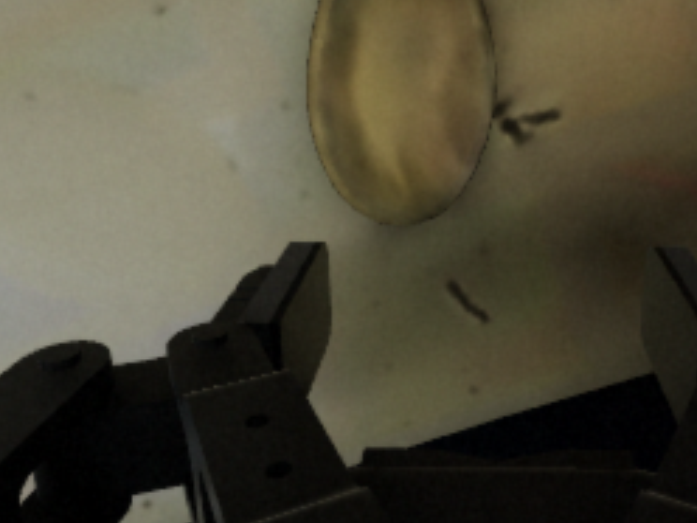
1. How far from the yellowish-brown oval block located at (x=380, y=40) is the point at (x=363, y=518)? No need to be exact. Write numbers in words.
Fourteen centimetres.
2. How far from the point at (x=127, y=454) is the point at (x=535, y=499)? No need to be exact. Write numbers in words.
Six centimetres.
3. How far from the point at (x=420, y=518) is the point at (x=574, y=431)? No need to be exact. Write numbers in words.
Sixteen centimetres.
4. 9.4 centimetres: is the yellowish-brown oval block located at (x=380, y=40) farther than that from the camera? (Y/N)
Y.
